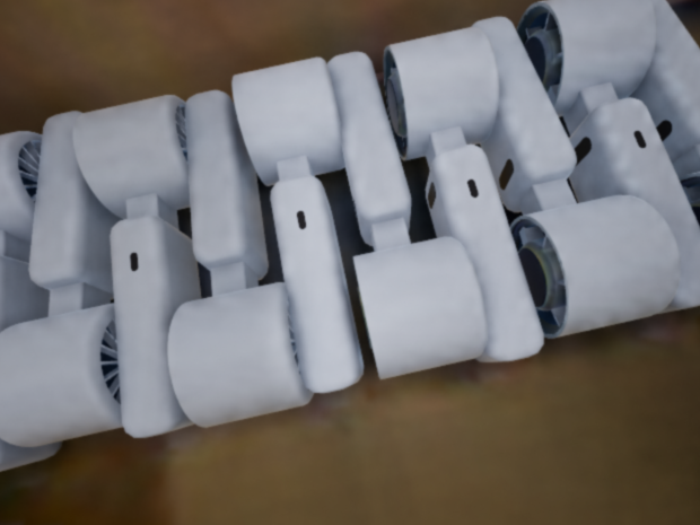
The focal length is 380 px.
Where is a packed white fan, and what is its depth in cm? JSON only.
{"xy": [309, 139], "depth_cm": 18.4}
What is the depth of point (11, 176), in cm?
18.0
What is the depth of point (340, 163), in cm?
20.0
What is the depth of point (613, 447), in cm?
17.8
